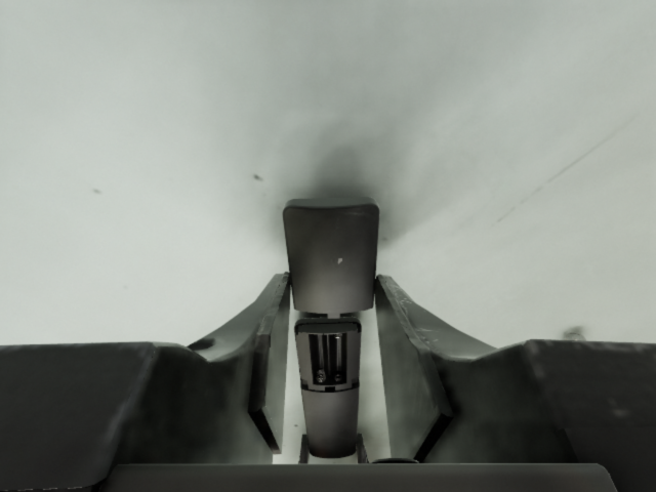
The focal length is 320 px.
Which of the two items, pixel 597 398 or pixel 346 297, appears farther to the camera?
pixel 346 297

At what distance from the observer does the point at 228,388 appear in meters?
0.058

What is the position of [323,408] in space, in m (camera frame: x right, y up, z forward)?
(-0.003, -0.109, 0.217)

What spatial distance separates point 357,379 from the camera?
8.28 inches

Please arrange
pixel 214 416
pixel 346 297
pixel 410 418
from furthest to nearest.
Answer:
1. pixel 346 297
2. pixel 410 418
3. pixel 214 416

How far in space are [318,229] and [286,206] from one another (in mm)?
15

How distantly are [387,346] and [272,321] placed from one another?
1.76 inches

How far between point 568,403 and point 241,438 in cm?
6.0

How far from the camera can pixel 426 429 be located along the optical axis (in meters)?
0.064

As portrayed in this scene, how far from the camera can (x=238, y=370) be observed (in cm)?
6.5

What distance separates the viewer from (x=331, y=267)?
13.6 centimetres

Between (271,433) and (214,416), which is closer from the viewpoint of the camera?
(214,416)

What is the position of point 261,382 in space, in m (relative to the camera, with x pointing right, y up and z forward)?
(-0.016, -0.032, 0.076)

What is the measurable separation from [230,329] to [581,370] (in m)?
0.074

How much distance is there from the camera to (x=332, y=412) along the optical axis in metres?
0.220

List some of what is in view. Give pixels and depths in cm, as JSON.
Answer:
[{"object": "black remote control", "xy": [327, 414], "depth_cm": 22.2}]

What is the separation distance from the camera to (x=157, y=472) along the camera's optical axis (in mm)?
26

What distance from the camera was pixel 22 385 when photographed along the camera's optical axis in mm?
30
